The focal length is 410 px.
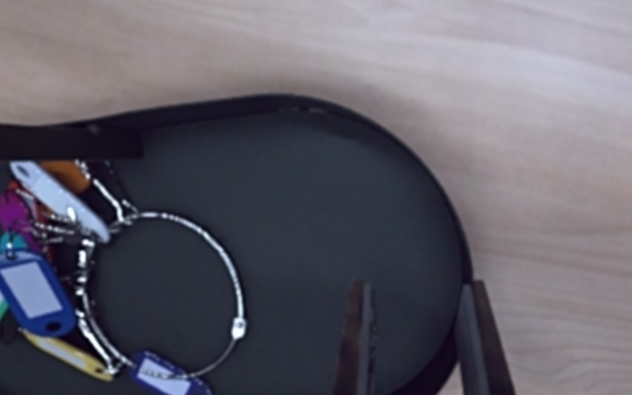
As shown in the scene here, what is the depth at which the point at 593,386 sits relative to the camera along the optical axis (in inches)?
6.34

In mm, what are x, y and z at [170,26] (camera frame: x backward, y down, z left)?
(-203, -70, 58)

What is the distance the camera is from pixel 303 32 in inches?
7.33

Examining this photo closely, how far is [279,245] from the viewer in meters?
0.20

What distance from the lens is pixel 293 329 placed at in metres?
0.20

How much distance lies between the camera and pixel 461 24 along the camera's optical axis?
0.17 metres

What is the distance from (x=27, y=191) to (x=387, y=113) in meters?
0.17

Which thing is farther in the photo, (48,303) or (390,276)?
(48,303)

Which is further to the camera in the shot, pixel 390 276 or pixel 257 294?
pixel 257 294

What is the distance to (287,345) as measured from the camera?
20.1 cm

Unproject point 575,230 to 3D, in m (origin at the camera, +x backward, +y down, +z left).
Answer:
(-0.159, 0.015, -0.115)

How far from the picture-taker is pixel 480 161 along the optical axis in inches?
6.64

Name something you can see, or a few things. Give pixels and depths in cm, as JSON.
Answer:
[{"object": "dark key stand", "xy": [361, 203], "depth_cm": 18.4}]

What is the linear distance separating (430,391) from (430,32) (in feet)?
0.49

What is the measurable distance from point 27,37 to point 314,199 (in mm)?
147

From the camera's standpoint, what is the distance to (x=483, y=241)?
0.17 m

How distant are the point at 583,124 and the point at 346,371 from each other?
140 millimetres
